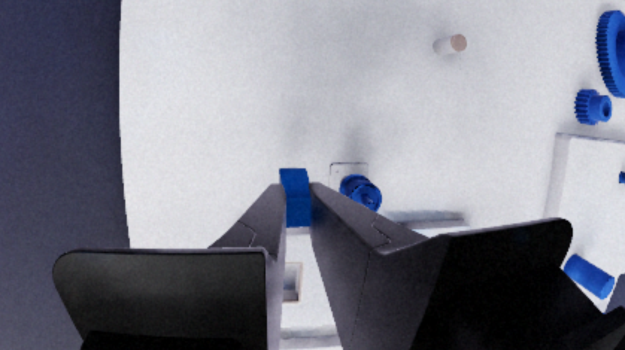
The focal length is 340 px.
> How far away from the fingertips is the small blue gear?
187 mm
